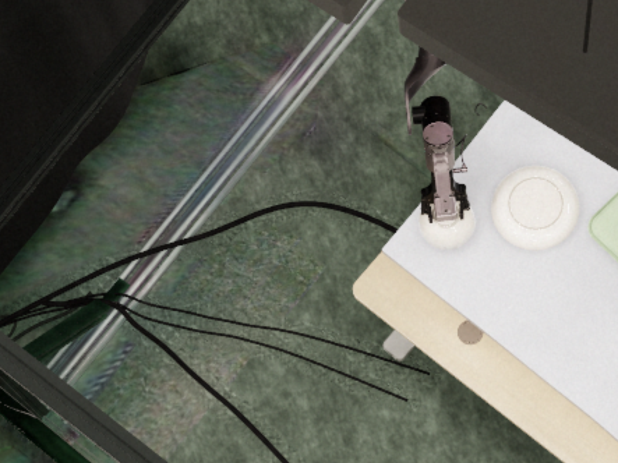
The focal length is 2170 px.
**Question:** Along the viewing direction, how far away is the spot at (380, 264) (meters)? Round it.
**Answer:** Around 4.4 m.

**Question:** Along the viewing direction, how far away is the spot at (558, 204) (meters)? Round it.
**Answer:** Around 4.4 m.

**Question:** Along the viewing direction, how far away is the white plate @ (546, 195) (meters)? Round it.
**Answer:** Around 4.4 m.

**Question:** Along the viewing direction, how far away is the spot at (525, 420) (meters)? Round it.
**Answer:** Around 4.3 m.

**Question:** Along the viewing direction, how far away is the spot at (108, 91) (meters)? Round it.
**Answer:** Around 4.2 m.

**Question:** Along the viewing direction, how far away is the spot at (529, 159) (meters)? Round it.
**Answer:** Around 4.4 m.

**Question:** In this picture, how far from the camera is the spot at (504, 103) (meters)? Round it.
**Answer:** That's 4.5 m.

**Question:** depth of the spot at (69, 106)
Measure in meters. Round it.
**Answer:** I'd say 4.2 m.

